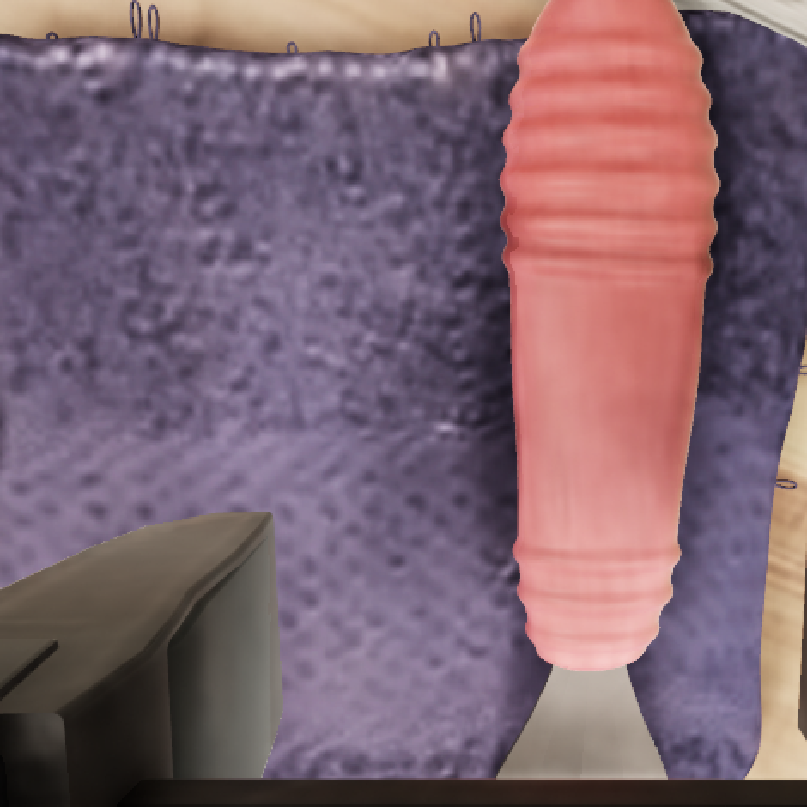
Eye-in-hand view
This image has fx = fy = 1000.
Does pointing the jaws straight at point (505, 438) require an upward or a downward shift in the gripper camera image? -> up
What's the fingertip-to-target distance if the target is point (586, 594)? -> 1.1 centimeters
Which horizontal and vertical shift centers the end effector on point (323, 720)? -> 2.6 centimeters left and 2.1 centimeters down
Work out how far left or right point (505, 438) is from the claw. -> 0.4 centimeters left
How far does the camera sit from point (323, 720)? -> 12.4 centimeters
